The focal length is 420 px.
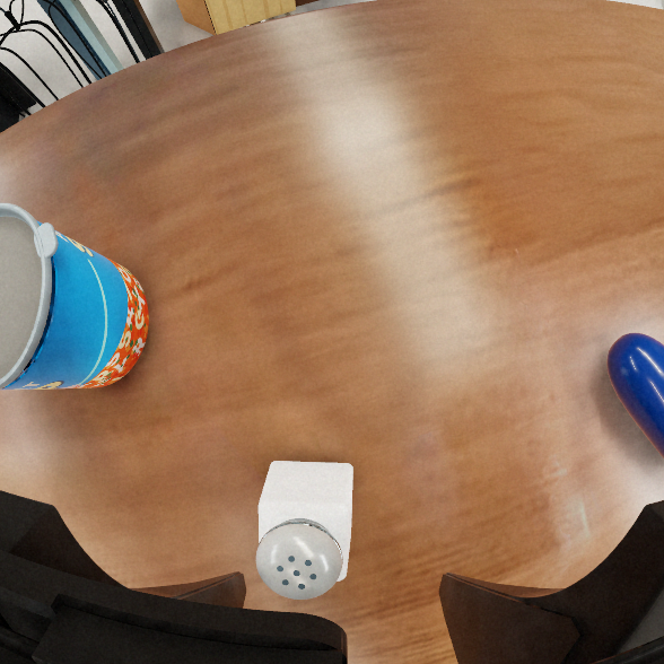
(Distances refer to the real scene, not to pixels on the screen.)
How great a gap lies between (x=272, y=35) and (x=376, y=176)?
0.118 meters

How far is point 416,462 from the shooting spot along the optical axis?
0.185 metres

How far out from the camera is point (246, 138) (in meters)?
0.201

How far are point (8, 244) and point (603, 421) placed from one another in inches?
10.92

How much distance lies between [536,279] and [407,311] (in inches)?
2.76

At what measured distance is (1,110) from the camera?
0.902 metres

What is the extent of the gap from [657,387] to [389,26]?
25.0 cm

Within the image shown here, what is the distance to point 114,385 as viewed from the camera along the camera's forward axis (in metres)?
0.189

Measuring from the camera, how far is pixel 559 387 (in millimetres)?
187

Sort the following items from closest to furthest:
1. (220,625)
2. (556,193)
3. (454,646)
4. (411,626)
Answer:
(220,625)
(454,646)
(411,626)
(556,193)

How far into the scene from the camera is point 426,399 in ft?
0.616

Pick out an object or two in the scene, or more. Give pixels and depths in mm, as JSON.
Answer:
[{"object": "white salt shaker", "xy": [311, 547], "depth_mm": 111}]

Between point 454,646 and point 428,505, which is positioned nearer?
point 454,646

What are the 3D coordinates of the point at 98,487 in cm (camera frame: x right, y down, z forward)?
(-12.1, 8.1, 18.4)

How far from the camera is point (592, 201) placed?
0.196 m

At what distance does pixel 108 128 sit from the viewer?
0.204 m

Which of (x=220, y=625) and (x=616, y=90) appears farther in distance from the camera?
(x=616, y=90)

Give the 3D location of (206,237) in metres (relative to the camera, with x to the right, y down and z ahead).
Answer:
(-0.062, -0.046, 0.196)
